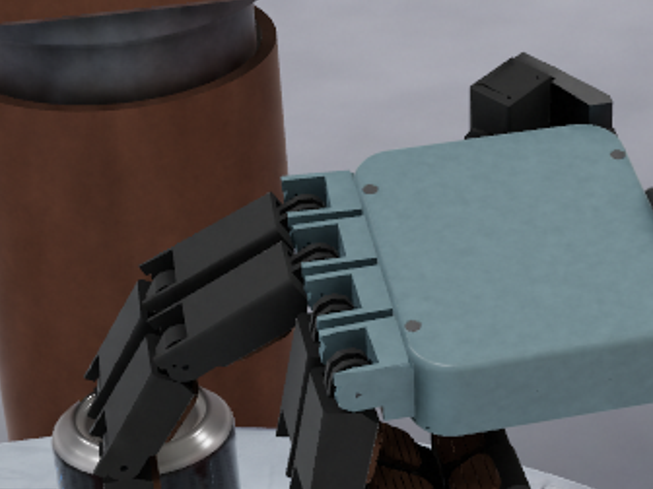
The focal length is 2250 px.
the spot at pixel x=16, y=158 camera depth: 1063 millimetres.
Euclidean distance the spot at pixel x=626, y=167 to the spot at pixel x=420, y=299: 92 millimetres.
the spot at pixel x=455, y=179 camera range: 724 millimetres.
